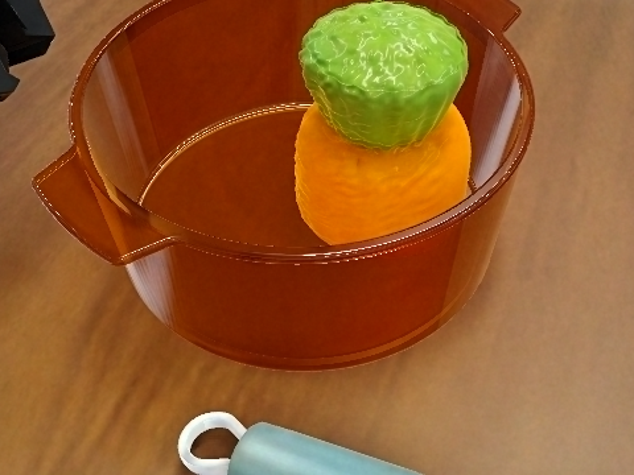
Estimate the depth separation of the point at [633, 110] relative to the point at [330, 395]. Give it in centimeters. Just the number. 5.3
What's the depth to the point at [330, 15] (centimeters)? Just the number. 15.8
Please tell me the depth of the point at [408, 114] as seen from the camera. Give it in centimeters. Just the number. 14.7
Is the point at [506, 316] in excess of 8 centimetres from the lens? Yep
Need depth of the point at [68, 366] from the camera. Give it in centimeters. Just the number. 16.2
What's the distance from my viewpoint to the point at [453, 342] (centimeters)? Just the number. 16.3
